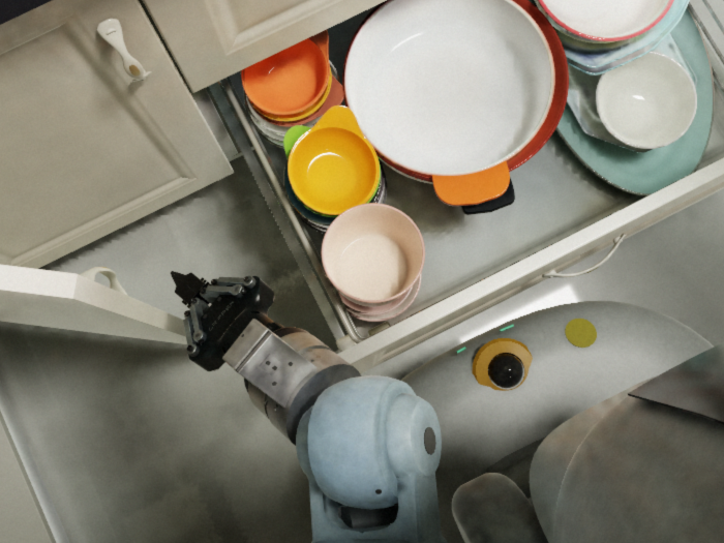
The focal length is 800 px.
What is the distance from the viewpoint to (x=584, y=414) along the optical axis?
55.8 cm

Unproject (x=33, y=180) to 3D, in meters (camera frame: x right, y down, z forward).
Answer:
(-0.367, -0.102, 0.887)

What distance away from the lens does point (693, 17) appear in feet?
3.53

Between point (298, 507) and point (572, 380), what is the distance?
1.565 feet

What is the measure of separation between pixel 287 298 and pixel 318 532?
696 millimetres

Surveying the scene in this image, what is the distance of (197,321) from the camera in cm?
70.6

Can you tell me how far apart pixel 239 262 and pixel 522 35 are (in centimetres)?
54.6

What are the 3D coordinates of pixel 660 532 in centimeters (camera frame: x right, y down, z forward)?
(10.6, 9.2, 28.7)

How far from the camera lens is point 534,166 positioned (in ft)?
3.57

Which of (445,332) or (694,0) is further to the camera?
(694,0)

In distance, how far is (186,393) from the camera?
122.6 centimetres

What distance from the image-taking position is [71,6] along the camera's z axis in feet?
2.05

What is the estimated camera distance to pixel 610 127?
1041 millimetres

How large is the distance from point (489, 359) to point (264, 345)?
1.525 feet

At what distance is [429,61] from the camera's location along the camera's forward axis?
40.92 inches

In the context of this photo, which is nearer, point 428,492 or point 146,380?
point 428,492

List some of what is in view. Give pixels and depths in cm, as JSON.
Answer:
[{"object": "white bowl", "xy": [658, 89], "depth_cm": 105.7}, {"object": "large round white dish", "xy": [427, 68], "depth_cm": 103.8}, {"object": "cream cabinet door", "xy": [93, 315], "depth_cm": 71.8}]

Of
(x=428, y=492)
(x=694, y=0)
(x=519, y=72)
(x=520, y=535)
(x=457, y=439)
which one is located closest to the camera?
(x=428, y=492)
